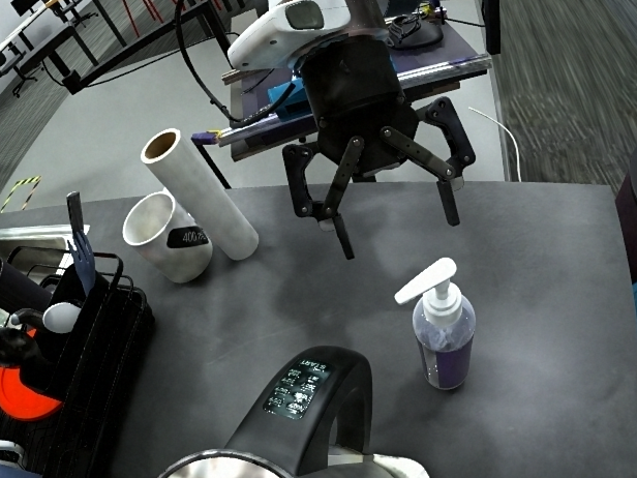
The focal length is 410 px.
The distance from the blue utensil at (84, 269) to the spot at (511, 347) is forty-six centimetres.
The z-distance from the camera to the blue utensil at (84, 269) is thirty-nine centimetres.
From the lens, the purple bottle at (442, 345) is about twenty-eight centimetres away.
Comparing the spot at (55, 324) with the spot at (283, 60), the object at greater depth is the spot at (55, 324).
From the viewpoint of this photo, the spot at (360, 285) is forty-nine centimetres away.
